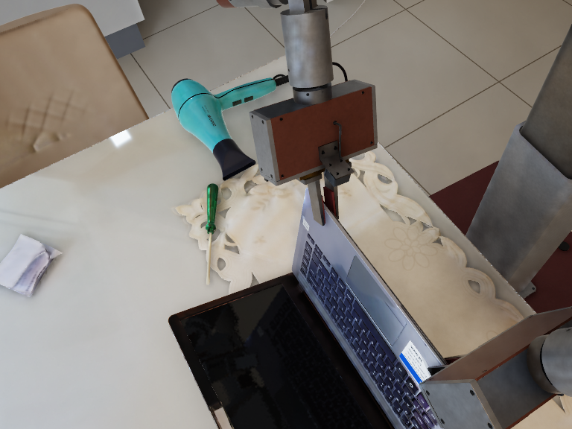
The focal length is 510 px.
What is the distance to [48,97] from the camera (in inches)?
46.13

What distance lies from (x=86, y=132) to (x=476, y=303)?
977mm

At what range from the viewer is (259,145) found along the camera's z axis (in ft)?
1.966

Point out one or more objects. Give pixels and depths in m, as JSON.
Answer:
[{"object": "teal hair dryer", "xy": [214, 129], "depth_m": 0.986}, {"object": "green handled screwdriver", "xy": [211, 208], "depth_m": 0.950}, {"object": "folded white paper", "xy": [17, 267], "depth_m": 0.927}]

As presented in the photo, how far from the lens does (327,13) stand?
0.547 m

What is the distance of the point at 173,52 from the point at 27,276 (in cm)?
169.2

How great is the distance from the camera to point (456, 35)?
228.2 centimetres

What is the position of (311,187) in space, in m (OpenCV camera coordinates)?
(0.033, -0.035, 0.654)

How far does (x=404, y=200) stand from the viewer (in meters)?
0.948

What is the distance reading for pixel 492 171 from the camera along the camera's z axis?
4.940ft

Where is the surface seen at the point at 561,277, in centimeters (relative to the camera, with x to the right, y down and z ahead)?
(71.6, 16.4, 131.7)

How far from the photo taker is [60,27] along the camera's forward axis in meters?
1.089

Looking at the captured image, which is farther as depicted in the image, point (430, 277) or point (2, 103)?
point (2, 103)

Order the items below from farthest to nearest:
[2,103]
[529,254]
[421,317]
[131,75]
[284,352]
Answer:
[131,75], [2,103], [529,254], [421,317], [284,352]

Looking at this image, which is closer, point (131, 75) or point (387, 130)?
point (387, 130)

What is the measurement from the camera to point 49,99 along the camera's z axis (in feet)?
3.854

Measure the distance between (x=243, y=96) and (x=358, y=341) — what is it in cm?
58.3

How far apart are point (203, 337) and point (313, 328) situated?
0.176 meters
